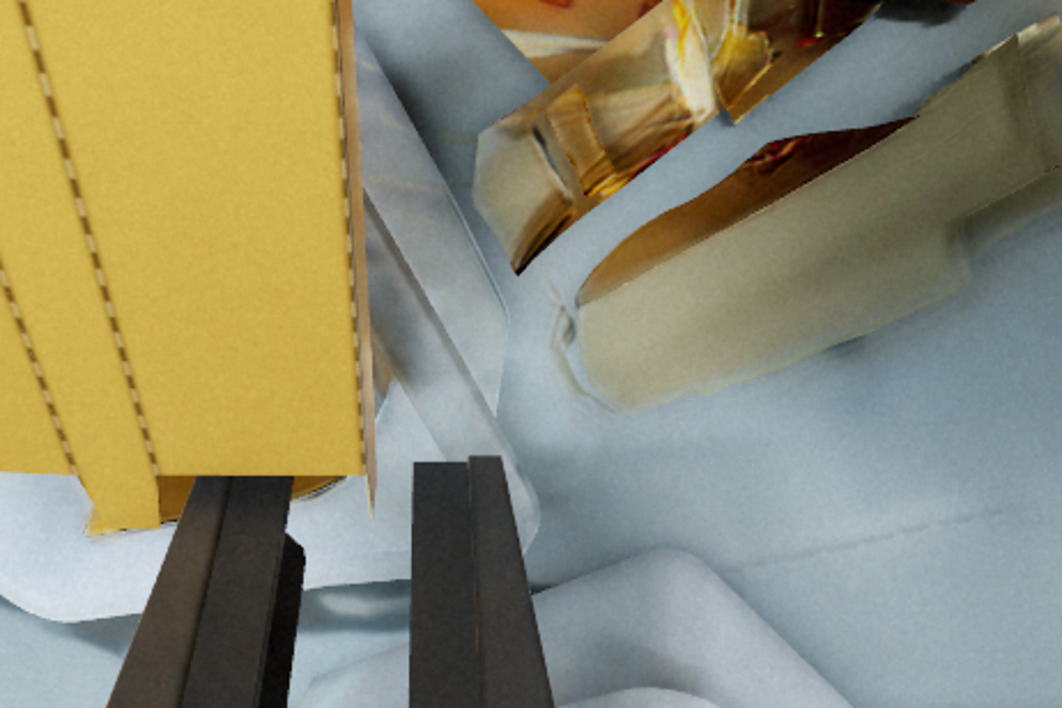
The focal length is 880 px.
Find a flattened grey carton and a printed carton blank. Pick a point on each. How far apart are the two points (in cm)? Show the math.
Flattened grey carton: at (824, 265), depth ≈ 24.8 cm
Printed carton blank: at (548, 162), depth ≈ 26.9 cm
Gap in the image plane ≈ 8.2 cm
Depth gap = 26.9 - 24.8 = 2.1 cm
Total distance = sqrt(gap in the image plane^2 + depth gap^2) = sqrt(8.2^2 + 2.1^2) = 8.5 cm
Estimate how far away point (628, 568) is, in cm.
37.2
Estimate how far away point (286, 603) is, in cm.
12.2
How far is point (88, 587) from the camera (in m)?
0.341
